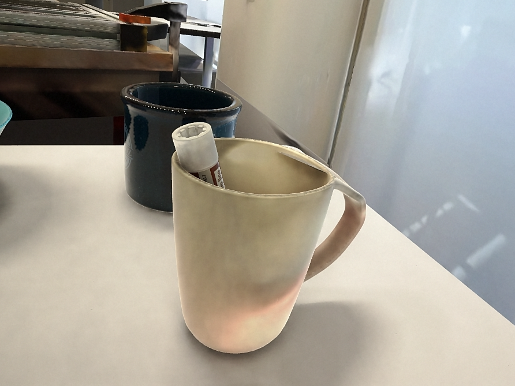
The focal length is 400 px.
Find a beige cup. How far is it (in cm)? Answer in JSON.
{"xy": [221, 241], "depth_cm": 17.8}
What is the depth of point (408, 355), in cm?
23.7
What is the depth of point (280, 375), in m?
0.210
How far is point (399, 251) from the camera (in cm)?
34.4
